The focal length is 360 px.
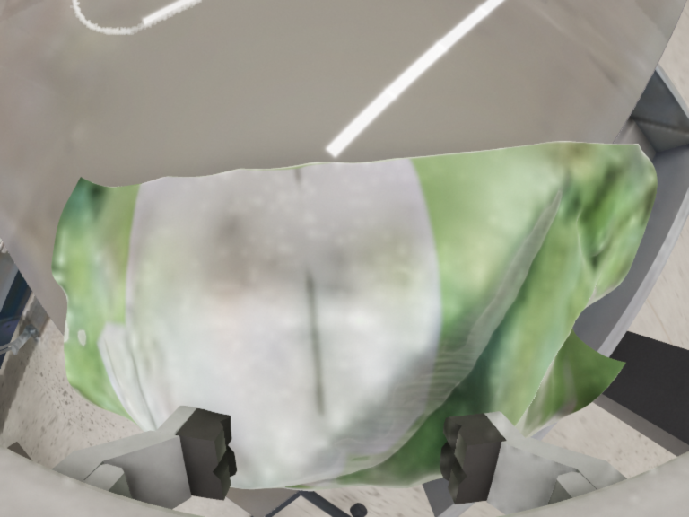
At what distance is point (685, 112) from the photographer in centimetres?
27.1

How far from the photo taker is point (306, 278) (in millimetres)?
76

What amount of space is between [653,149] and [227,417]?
59.1 centimetres

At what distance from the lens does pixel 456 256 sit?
0.260 ft

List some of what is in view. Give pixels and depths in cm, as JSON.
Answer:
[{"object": "green white chip bag", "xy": [377, 321], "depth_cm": 7.6}]

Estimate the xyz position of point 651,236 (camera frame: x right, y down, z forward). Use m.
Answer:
(0.341, -0.024, 0.291)

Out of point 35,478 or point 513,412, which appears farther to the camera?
point 513,412

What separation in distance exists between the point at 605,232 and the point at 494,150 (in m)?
0.05

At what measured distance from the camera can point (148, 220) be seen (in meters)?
0.09

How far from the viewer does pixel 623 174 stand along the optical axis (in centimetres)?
8.7

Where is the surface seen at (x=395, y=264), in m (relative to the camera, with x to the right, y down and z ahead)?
(0.011, 0.001, 0.079)

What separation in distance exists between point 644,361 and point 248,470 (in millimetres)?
700

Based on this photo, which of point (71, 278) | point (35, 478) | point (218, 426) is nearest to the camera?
point (35, 478)

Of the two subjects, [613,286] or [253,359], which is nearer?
[253,359]

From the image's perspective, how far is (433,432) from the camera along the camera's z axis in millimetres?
83

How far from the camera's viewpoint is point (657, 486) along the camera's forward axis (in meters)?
0.03

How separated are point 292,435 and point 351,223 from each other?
5.2 cm

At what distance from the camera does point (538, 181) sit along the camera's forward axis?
0.08 meters
